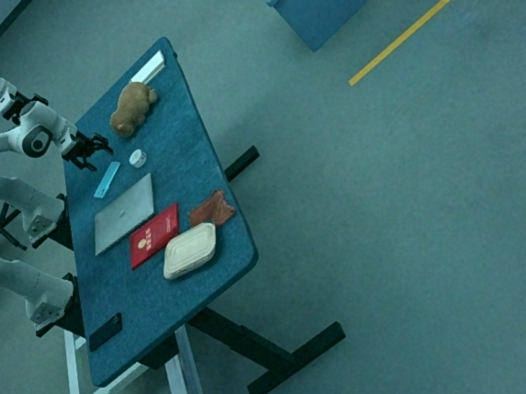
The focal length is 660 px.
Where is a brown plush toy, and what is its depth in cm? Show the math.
Position in the image: (135, 112)
Endpoints: (116, 134), (145, 84)
Size in pixels = √((145 - 116)² + (134 - 84)²) = 58 px
Actual size ≈ 22.9 cm
Depth = focal length × actual size / size in pixels = 660 × 22.9 / 58 = 260.6 cm
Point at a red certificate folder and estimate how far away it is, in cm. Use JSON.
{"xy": [156, 230], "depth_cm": 226.5}
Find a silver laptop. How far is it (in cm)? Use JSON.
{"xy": [128, 207], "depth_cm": 244.5}
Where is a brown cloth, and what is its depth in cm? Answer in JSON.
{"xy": [212, 207], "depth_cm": 211.8}
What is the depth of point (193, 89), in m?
4.02
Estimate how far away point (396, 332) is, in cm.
234.4
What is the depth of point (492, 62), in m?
2.60
